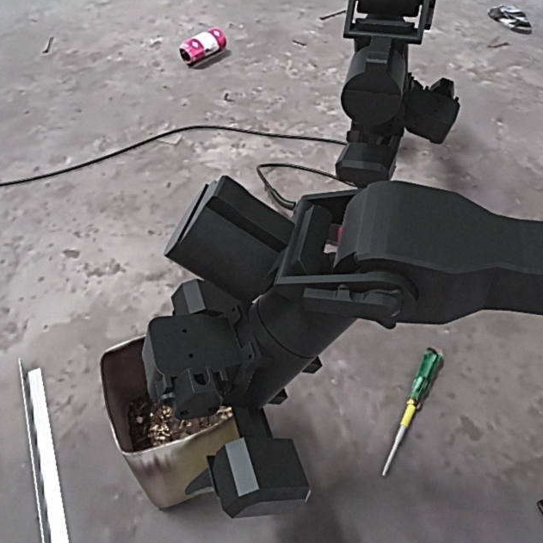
What distance separates the green yellow screwdriver at (425, 372) from the camera in centimetres? 60.9cm
Check if the pink can at (214, 44) is closer to camera than the silver metal angle strip at (50, 496). no
What's farther from the viewpoint: the spot at (285, 328) or the spot at (364, 46)? the spot at (364, 46)
Determine whether the spot at (496, 226) is positioned at a distance of less than 10cm from the camera. no
Between the spot at (247, 404) and the spot at (382, 116), which is at greater depth? the spot at (382, 116)
How distant is the green yellow screwdriver at (425, 372) from the pink can at (214, 44) in centimetres? 88.8cm
Find the real distance, not the image one, between the spot at (197, 327) and the silver metal angle strip at (50, 496). I need it in centimetres. 34.0cm
From where this photo was taken, how far away is the spot at (197, 327) in centimetres? 33.7cm
